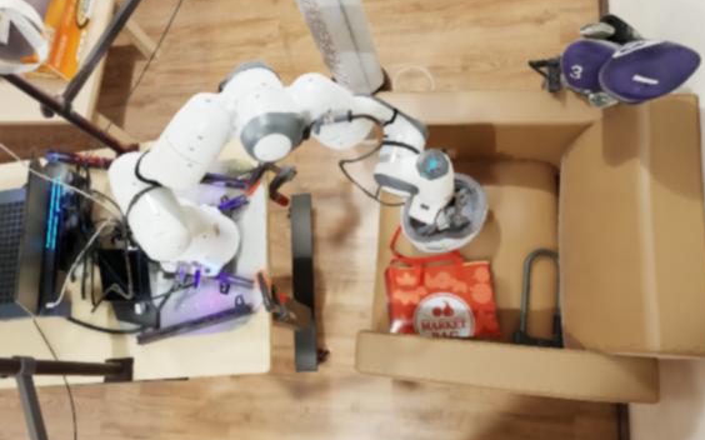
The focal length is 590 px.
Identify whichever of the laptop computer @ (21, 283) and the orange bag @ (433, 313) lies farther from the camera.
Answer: the orange bag
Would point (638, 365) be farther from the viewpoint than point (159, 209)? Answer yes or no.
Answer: yes
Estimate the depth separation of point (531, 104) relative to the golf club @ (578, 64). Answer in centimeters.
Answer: 36 cm
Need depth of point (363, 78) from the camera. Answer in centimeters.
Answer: 186 cm
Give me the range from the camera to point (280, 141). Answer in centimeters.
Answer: 104 cm
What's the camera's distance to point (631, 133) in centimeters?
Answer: 135 cm
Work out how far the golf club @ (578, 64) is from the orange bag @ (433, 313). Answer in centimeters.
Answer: 77 cm
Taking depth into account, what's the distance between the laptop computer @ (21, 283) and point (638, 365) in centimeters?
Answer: 139 cm
